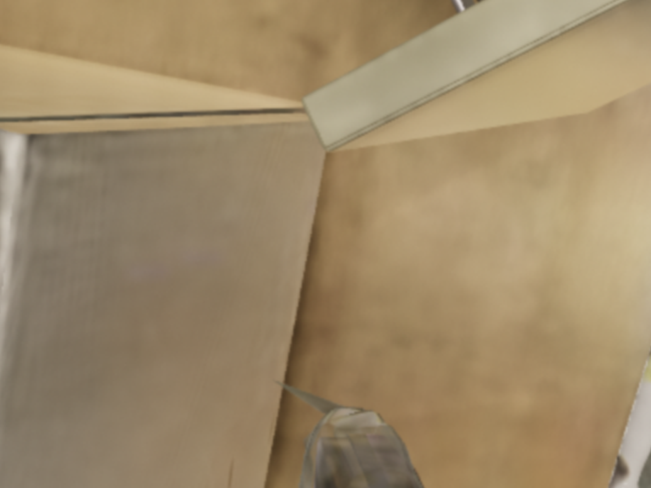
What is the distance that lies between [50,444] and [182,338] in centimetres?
9.4

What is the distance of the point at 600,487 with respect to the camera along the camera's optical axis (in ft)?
1.968

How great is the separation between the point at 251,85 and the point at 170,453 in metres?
0.231

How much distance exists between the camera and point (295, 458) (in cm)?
65.0

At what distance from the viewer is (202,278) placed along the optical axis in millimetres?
467

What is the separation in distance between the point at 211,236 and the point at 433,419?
0.209 m

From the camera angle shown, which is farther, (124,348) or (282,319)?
(282,319)

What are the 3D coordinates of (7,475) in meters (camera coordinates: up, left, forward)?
(-0.071, 0.097, 0.356)

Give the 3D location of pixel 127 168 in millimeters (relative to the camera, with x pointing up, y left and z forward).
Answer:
(25, 64, 386)

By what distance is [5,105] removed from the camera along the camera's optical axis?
1.233 feet

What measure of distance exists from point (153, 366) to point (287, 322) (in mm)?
147

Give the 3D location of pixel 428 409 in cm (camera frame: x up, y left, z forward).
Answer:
(-8.6, -5.3, 62.3)

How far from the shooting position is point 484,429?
0.615 metres

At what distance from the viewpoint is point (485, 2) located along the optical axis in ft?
0.541

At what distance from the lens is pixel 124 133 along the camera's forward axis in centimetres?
37.9

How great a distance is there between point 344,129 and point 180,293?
28.5cm

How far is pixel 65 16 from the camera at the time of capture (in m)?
0.663

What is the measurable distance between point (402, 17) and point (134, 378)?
26.1 centimetres

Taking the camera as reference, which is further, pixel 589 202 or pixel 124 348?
pixel 589 202

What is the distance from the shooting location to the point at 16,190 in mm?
327
